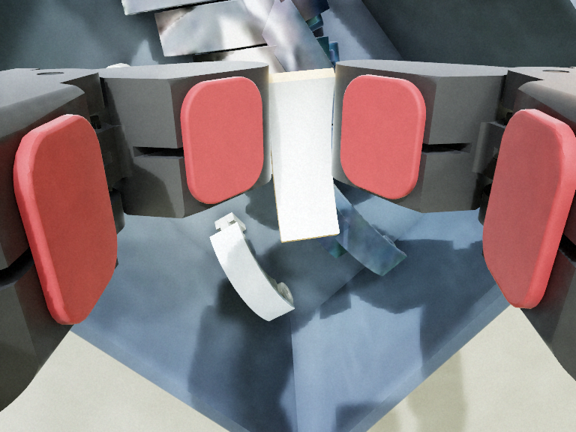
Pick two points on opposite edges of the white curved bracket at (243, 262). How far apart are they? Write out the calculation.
Real size ≈ 7.5 cm
Endpoints: (215, 221), (280, 315)
Size in the image = √((280 - 215)² + (315 - 221)²) = 114 px
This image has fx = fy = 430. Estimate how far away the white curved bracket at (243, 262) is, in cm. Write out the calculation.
Depth = focal length · real size / size in the image = 430 · 7.5 / 114 = 28.3 cm
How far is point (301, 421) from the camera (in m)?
0.26
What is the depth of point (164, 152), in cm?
11.9
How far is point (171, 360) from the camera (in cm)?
22.6
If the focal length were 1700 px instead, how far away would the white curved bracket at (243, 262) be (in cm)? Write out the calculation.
Depth = focal length · real size / size in the image = 1700 · 7.5 / 114 = 111.8 cm
